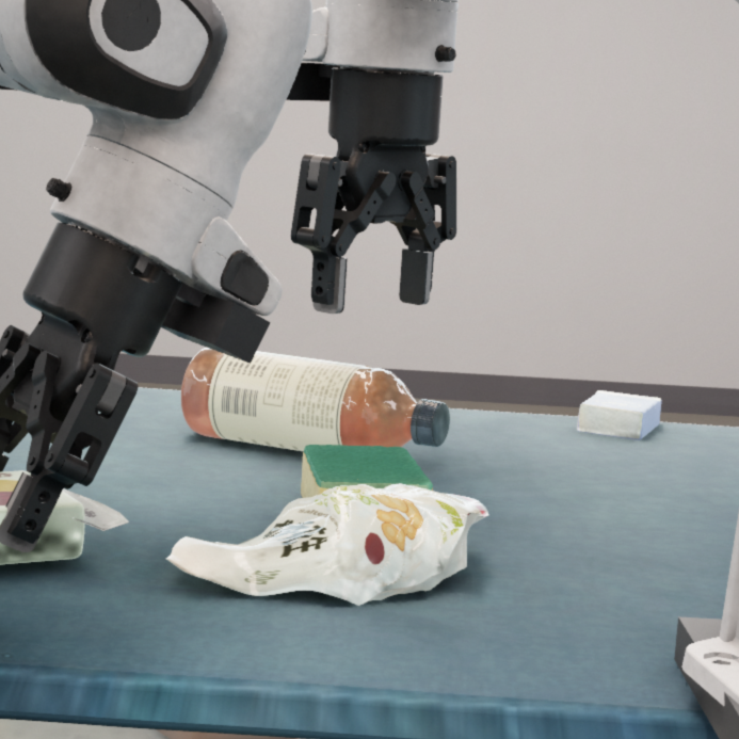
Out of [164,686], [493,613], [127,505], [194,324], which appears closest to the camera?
[164,686]

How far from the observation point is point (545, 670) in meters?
0.878

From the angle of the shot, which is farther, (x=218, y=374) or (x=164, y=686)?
(x=218, y=374)

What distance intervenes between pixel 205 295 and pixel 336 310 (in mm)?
214

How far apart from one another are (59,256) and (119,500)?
0.680ft

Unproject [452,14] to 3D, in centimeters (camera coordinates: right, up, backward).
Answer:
(5.5, 23.4, -123.2)

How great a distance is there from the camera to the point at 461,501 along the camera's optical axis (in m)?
1.052

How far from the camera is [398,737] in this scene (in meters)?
0.835

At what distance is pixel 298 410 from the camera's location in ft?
4.175

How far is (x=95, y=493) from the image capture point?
1154mm

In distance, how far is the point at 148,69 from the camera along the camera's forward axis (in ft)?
3.080

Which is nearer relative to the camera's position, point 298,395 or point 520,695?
point 520,695

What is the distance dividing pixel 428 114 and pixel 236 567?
1.292ft

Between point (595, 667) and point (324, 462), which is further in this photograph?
point (324, 462)

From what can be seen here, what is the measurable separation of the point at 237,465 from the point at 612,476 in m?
0.260

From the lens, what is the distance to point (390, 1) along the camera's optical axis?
1205 mm

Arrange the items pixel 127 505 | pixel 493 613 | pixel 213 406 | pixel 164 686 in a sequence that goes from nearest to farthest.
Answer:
pixel 164 686, pixel 493 613, pixel 127 505, pixel 213 406

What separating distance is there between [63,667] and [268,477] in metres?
0.397

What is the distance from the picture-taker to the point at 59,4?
91.3cm

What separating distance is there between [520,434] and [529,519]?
0.853ft

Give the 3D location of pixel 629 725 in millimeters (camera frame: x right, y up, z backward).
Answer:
(116, -158, -832)

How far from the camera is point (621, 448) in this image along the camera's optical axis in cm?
138.6

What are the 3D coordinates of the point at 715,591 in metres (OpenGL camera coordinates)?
(0.189, -0.122, -1.027)
